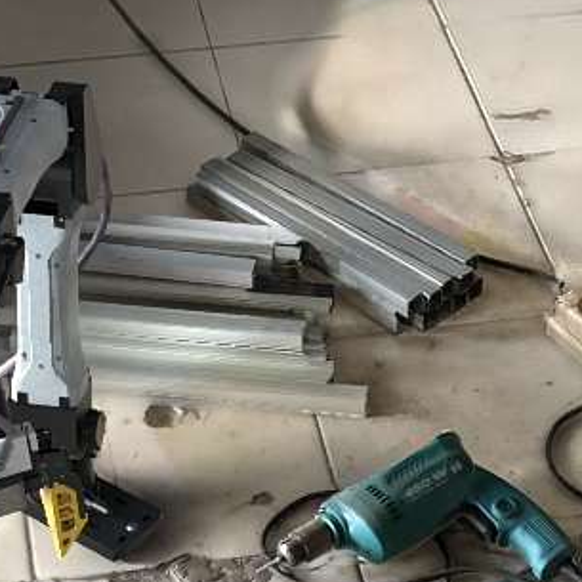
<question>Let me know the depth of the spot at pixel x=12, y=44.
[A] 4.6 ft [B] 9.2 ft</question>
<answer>[B]</answer>
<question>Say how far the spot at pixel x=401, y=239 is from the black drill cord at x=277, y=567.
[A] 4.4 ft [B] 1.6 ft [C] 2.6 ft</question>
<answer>[B]</answer>
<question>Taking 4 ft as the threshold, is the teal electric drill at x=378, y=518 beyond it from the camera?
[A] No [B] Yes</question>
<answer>[B]</answer>
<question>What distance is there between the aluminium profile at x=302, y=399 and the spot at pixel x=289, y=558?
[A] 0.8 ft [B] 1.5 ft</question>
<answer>[A]</answer>
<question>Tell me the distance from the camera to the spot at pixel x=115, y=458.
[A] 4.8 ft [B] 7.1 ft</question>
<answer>[B]</answer>
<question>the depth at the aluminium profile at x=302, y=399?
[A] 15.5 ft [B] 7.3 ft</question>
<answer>[B]</answer>
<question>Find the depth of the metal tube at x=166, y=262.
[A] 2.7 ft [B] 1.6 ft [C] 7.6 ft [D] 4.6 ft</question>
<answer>[C]</answer>
